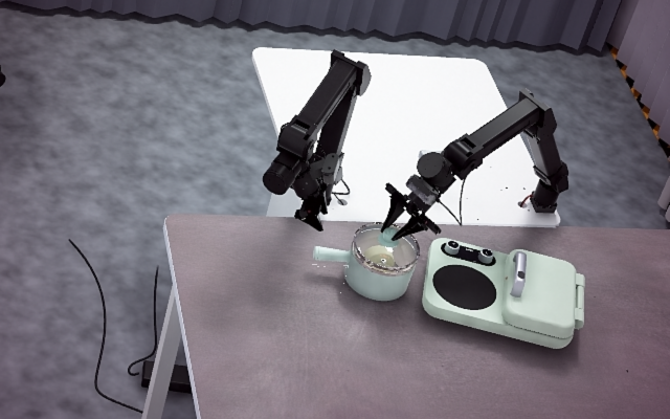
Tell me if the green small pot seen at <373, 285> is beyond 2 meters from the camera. yes
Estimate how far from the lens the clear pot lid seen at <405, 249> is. Around 4.06 meters.
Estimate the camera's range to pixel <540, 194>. I'd estimate 4.46 meters.
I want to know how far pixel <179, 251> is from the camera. Maybe 4.05 meters.
